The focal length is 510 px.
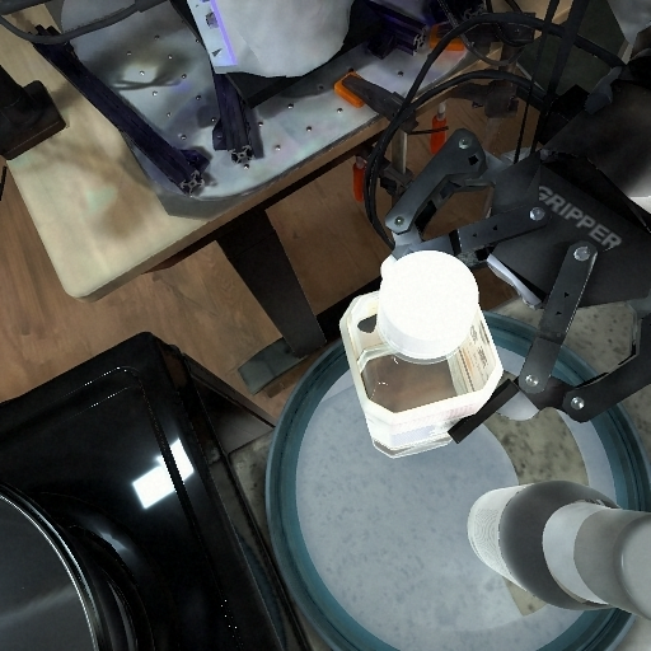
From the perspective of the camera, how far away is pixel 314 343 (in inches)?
47.11

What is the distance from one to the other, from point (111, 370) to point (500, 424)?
283 mm

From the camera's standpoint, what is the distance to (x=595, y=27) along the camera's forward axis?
1.537 m

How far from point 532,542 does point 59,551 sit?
22.2 cm

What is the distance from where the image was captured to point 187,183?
53.5 cm

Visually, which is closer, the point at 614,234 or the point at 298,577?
the point at 614,234

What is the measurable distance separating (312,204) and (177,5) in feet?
2.888

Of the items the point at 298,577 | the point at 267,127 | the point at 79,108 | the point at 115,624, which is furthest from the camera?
the point at 79,108

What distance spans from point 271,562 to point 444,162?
0.290m

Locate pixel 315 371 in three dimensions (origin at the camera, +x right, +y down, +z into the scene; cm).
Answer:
(-0.7, 3.6, 38.9)

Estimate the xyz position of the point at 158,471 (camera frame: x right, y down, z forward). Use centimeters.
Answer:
(-11.3, 9.8, 34.4)

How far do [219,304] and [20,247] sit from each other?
0.684 m

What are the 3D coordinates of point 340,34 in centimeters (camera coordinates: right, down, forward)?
(1.5, -30.8, 53.8)

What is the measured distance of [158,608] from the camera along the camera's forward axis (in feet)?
1.012

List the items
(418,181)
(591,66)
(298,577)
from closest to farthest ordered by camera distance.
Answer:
(418,181) → (298,577) → (591,66)

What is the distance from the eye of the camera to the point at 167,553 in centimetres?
32.5

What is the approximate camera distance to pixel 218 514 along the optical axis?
1.035 feet

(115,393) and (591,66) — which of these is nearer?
(115,393)

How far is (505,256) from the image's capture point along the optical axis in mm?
231

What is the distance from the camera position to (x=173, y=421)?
33.9 cm

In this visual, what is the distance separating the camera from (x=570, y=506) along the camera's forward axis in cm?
19.1

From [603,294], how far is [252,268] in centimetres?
60.5

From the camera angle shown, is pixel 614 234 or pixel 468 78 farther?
pixel 468 78
